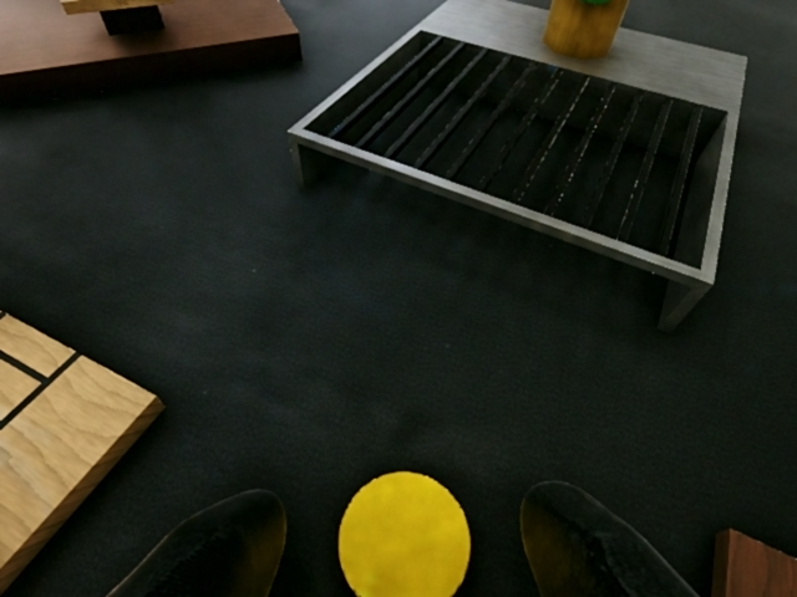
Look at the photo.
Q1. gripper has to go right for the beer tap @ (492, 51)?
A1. yes

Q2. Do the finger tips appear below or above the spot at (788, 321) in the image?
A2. below

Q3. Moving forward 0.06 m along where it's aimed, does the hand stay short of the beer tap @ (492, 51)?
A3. yes

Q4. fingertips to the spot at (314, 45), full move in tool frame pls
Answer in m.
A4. 0.048 m left, 0.166 m up and 0.187 m forward

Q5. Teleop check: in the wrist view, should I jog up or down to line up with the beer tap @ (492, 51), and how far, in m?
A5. 0.143 m up

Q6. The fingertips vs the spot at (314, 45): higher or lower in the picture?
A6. lower

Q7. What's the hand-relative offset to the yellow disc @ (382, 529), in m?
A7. 0.004 m left, 0.008 m down and 0.007 m forward

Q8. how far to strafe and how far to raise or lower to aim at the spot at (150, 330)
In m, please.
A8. 0.077 m left and 0.030 m up

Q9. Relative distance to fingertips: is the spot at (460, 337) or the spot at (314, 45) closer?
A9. the spot at (460, 337)

